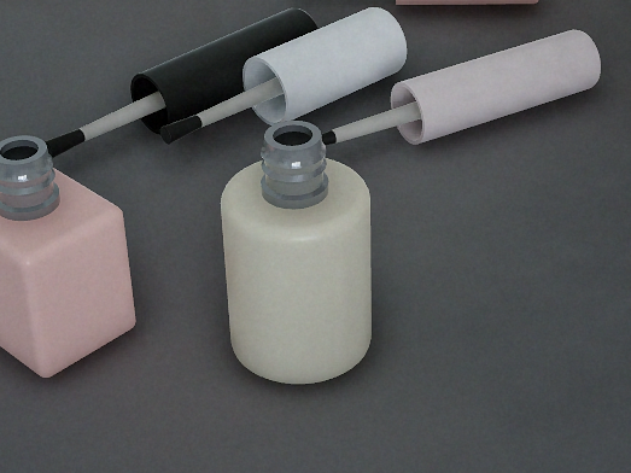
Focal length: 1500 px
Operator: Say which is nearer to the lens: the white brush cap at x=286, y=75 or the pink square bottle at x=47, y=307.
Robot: the pink square bottle
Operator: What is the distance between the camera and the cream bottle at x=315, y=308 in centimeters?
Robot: 29.0 centimeters
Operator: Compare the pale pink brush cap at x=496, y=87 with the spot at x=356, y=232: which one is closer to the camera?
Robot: the spot at x=356, y=232
